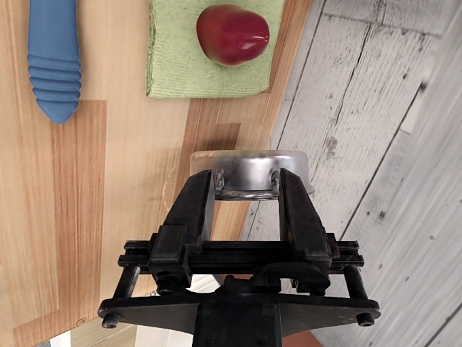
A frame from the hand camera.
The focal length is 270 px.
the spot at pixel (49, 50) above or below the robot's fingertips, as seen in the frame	above
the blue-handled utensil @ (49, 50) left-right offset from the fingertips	9.6 cm to the left
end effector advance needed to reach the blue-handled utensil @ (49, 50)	3.0 cm
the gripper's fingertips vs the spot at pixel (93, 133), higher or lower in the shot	lower
